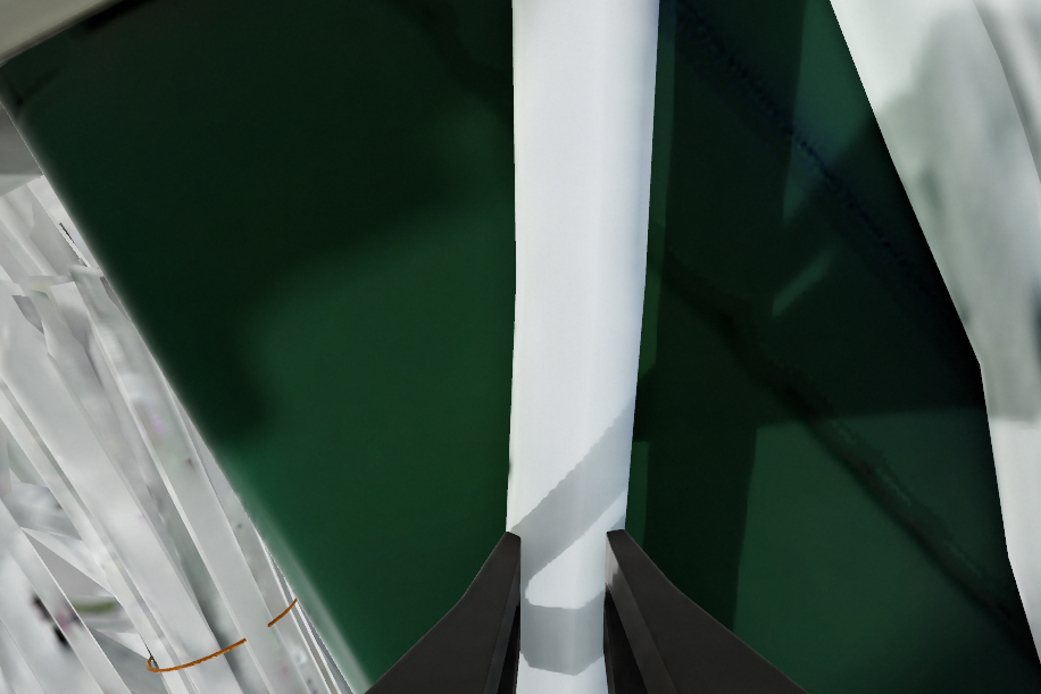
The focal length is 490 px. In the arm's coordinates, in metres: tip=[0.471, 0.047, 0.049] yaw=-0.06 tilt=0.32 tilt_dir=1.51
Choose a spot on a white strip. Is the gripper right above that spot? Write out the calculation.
White strip: at (997, 240)
Where the gripper would land: (557, 498)
Gap right in the image ≈ 0.110 m
Gap up in the image ≈ 0.073 m
Image right, in the arm's axes = (cos(yaw), sin(yaw)) = (cos(-0.06), sin(-0.06)) = (0.998, -0.060)
Image up, in the arm's axes = (-sin(yaw), cos(yaw)) = (0.060, 0.998)
Move = gap right × image right + gap up × image up = 0.110 × (0.998, -0.060) + 0.073 × (0.060, 0.998) = (0.114, 0.066) m
Target = tip + move = (0.471, 0.047) + (0.114, 0.066) = (0.585, 0.113) m
Length of the move = √(0.114² + 0.066²) = 0.132 m
Lined up (within 0.02 m)? 0.132 ≥ 0.02, so no
